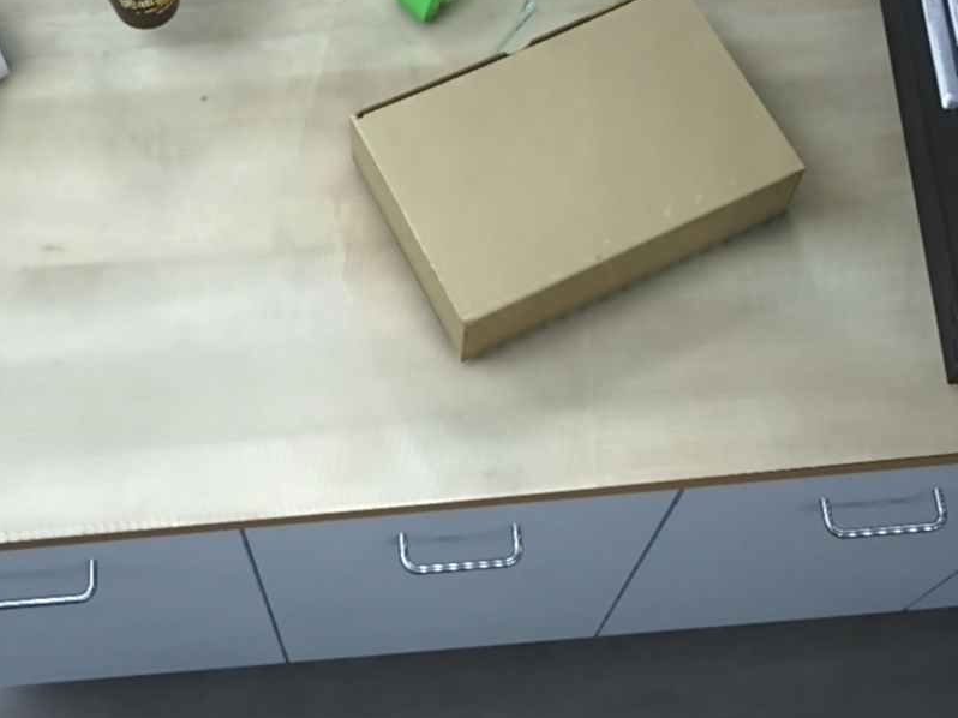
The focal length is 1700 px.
the brown cardboard box at (573, 147) width estimate: 0.7 ft
Euclidean distance the brown cardboard box at (573, 147) to the dark brown paper cup at (147, 1): 1.3 ft
the brown cardboard box at (573, 147) tip-to-tip length: 1.1 ft
